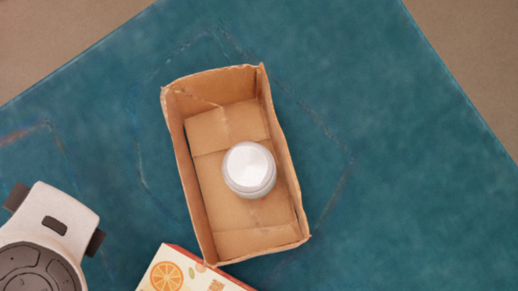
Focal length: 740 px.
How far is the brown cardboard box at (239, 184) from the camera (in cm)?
104.1
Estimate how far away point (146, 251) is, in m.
1.065
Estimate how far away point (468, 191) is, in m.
1.010
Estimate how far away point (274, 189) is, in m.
1.041
